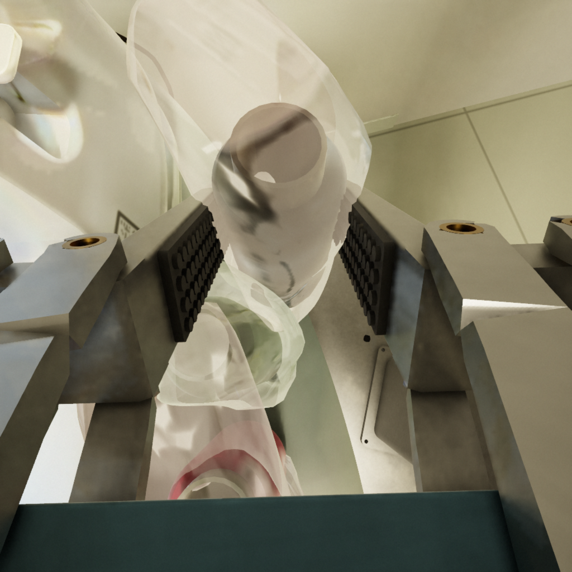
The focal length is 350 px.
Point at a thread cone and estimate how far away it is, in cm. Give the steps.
Pixel: (258, 120)
Endpoints: (183, 179), (345, 94)
Size in pixels = sqrt((345 - 183)^2 + (179 - 94)^2) = 183 px
Physical size: about 4.9 cm
Distance = focal length * physical size / size in pixels = 350 * 4.9 / 183 = 9.4 cm
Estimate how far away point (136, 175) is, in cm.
19.3
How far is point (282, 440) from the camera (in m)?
0.227
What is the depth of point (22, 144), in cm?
12.6
